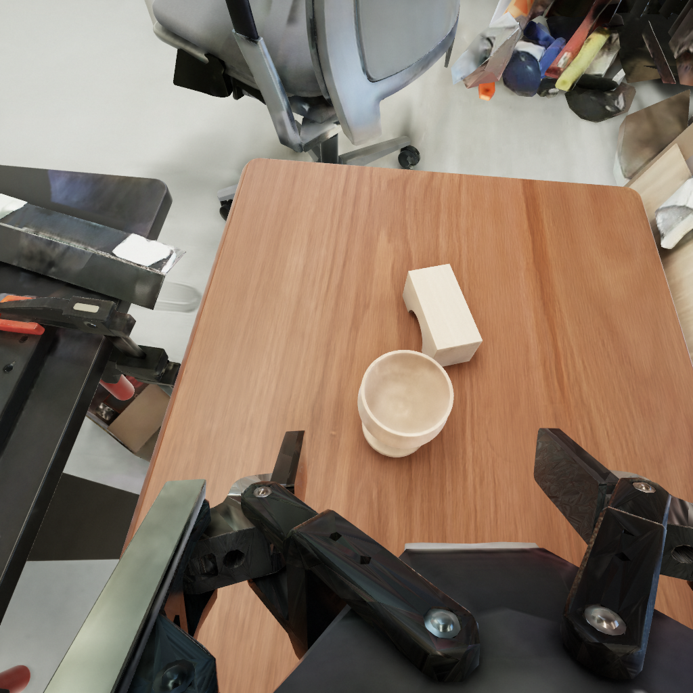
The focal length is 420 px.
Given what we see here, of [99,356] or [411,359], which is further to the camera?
[99,356]

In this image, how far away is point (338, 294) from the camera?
303mm

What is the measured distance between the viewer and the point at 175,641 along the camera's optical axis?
6.7 cm

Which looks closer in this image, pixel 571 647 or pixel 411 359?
pixel 571 647

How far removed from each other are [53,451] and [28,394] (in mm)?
53

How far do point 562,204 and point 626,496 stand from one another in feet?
1.01

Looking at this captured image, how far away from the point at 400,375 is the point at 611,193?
0.27m

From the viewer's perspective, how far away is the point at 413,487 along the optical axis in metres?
0.24

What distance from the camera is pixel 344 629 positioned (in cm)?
7.3

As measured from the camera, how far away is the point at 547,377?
0.900 feet

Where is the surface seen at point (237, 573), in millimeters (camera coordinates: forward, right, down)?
(105, -28, 57)

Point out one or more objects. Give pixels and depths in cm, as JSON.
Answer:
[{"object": "light wood goblet", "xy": [403, 378], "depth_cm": 23.1}, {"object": "long black bar", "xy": [86, 247], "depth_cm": 35.4}]

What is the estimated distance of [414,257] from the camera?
31.9 cm

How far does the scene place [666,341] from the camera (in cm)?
28.8

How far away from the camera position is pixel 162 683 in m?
0.06

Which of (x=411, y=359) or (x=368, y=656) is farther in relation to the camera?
(x=411, y=359)

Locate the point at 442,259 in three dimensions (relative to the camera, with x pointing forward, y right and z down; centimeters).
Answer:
(31.9, 7.4, -6.7)

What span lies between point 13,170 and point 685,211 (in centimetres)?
60.6
